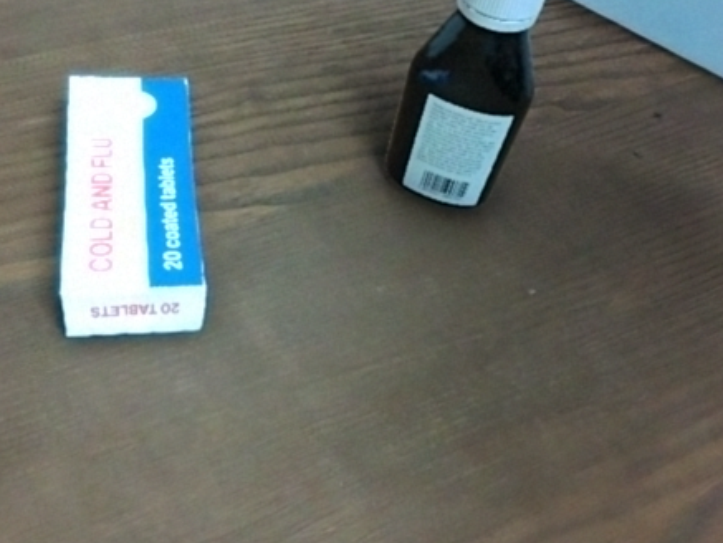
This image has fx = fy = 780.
Q1. Who is nearer to the camera, the point at <242, 194> or the point at <320, 487>?
A1. The point at <320, 487>

Q2. The dark bottle at <474, 103> and the white box at <131, 194>: distance?
A2. 14 cm

Q3. Which lies at the greater depth: the point at <131, 540> or the white box at <131, 194>?
A3. The white box at <131, 194>

Q4. Depth of the point at <320, 288> from the viewer?
A4. 32 cm

